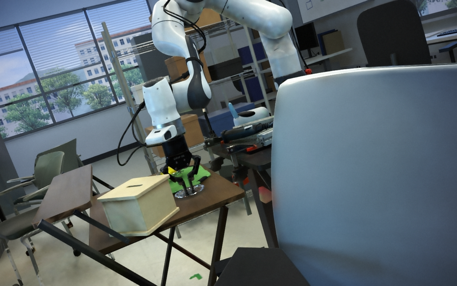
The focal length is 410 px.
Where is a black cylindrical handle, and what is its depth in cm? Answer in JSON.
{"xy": [229, 137], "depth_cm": 157.1}
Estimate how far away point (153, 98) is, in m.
1.18
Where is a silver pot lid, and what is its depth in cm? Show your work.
Pixel: (182, 193)
Opposite edges: (174, 196), (204, 186)
Size in the image = √((204 - 174)² + (196 - 186)²) = 32 px
True size ≈ 9.6 cm
Distance from the camera = focal length · true size / size in the image = 410 · 9.6 / 32 = 123.0 cm
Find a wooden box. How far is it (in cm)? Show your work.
Pixel: (130, 213)
Opposite edges: (108, 222), (171, 192)
Size in the image = √((171 - 108)² + (222 - 192)²) = 70 px
True size ≈ 18.9 cm
Distance from the camera = focal length · true size / size in the image = 410 · 18.9 / 70 = 110.7 cm
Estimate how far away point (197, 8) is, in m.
1.42
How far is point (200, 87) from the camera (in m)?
1.24
